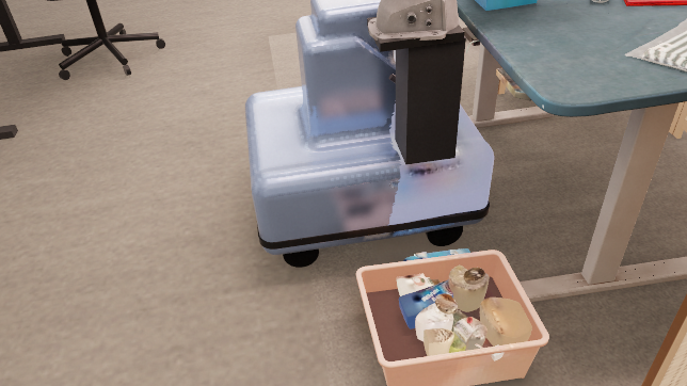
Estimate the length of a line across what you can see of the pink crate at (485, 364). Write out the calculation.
Actual size ≈ 41.9 cm
Edges: (371, 333), (534, 308)
Size in pixels = √((534 − 371)² + (333 − 308)²) = 165 px
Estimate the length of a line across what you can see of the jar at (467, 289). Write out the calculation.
Actual size ≈ 12.7 cm
Edges: (465, 312), (469, 268)
Size in pixels = √((469 − 465)² + (312 − 268)²) = 44 px
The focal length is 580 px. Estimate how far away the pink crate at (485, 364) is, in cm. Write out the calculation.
Distance = focal length × actual size / size in pixels = 580 × 41.9 / 165 = 147.3 cm
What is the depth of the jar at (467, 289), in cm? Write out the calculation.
Distance = focal length × actual size / size in pixels = 580 × 12.7 / 44 = 167.4 cm
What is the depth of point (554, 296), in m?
1.717
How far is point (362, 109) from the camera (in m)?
1.705
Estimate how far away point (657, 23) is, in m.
1.350
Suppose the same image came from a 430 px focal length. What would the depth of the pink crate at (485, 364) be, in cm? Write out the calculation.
Distance = focal length × actual size / size in pixels = 430 × 41.9 / 165 = 109.2 cm
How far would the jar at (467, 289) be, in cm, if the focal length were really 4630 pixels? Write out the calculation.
Distance = focal length × actual size / size in pixels = 4630 × 12.7 / 44 = 1336.4 cm
